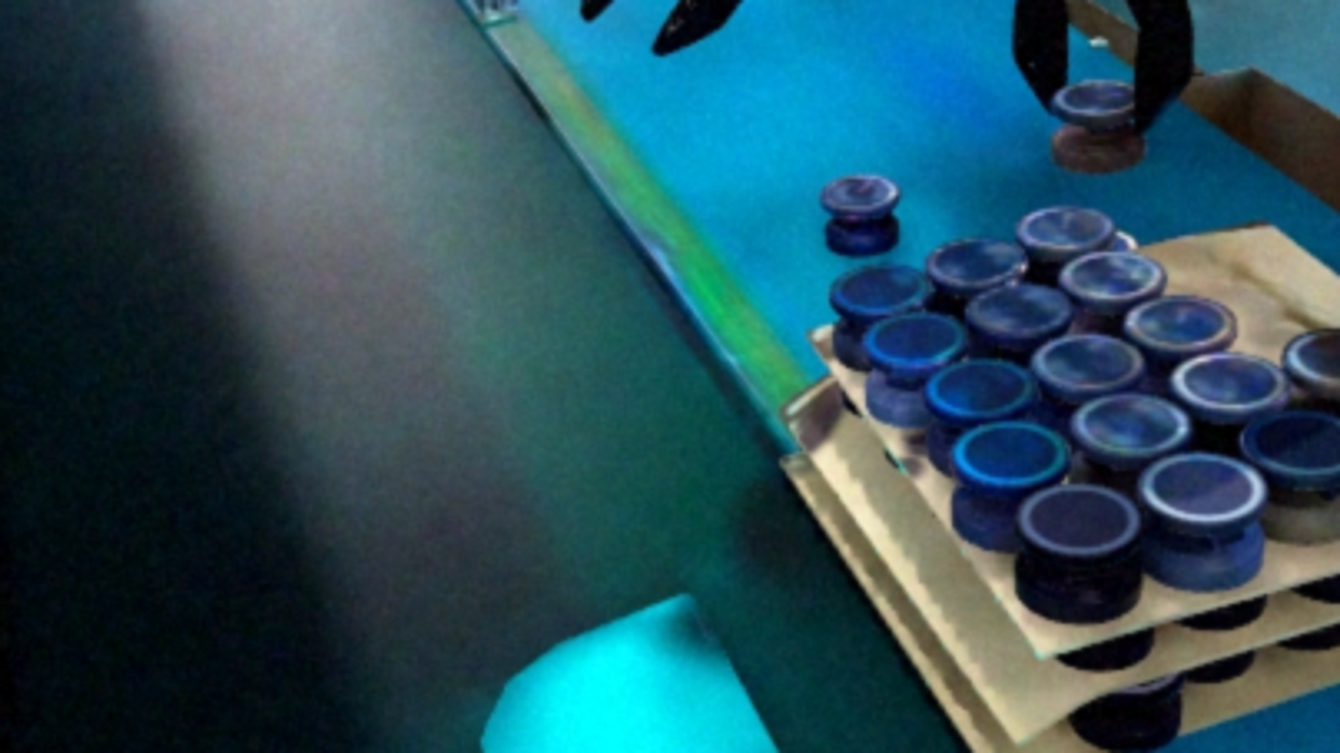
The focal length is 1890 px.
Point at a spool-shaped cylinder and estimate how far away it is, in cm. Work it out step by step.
Location: (1275, 446)
Edge pixels: (1305, 412), (1305, 546)
Apparent size = 546 − 412 = 134 px
True size ≈ 7.1 cm
Depth = focal length × true size / apparent size = 1890 × 7.1 / 134 = 100.1 cm
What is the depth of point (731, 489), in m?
1.237
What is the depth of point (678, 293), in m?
1.438
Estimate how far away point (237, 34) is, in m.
2.054
